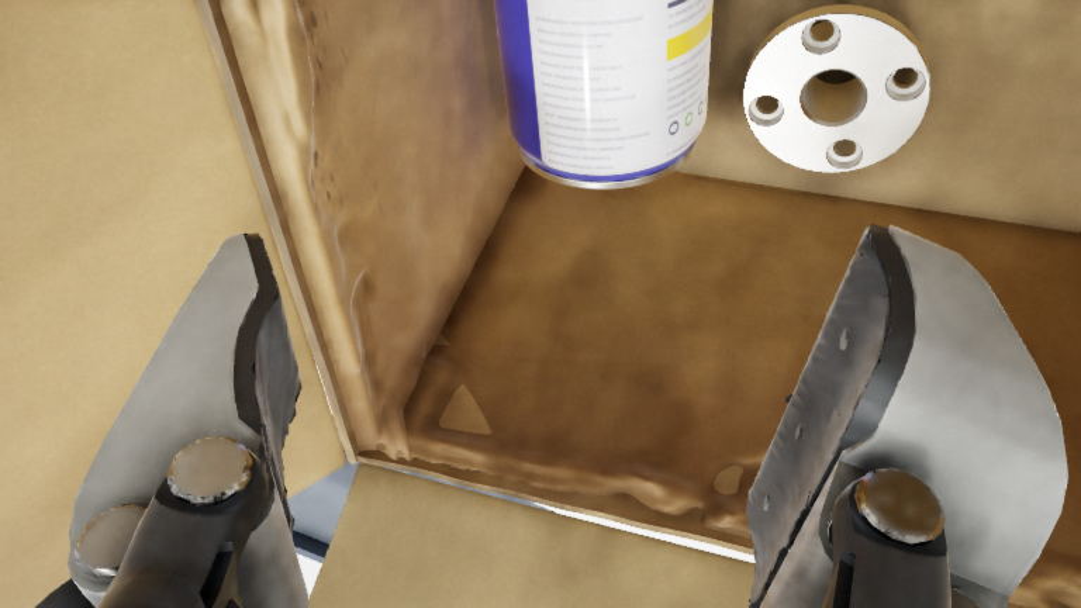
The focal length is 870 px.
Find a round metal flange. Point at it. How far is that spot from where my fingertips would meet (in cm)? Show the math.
Where the fingertips would meet: at (560, 264), depth ≈ 13.2 cm
Round metal flange: at (895, 109), depth ≈ 26.5 cm
Forward = object depth - fingertip depth = 26.5 - 13.2 = 13.3 cm
Right of the fingertips ≈ 10.6 cm
Down from the fingertips ≈ -5.4 cm
Straight-line distance = sqrt(forward^2 + right^2 + down^2) = sqrt(13.3^2 + 10.6^2 + (-5.4)^2) = 17.8 cm
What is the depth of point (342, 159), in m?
0.201
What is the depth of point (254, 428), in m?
0.098
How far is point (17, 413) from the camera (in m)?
0.172
